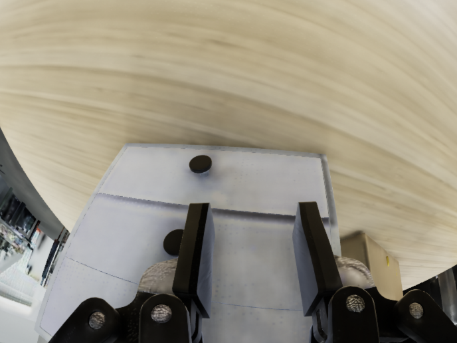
The camera depth at the surface at <68, 131> is 163 mm.
The camera depth at the surface at <246, 18> is 92 mm.
The camera depth at the surface at <82, 179> is 222 mm.
The side-to-side move that centers the gripper on the surface at <246, 18> is 4 mm left.
In the photo, the surface at <82, 179> is found to the left of the gripper.
The left/right displacement of the surface at <68, 131> relative to the tool tip is 180 mm left.
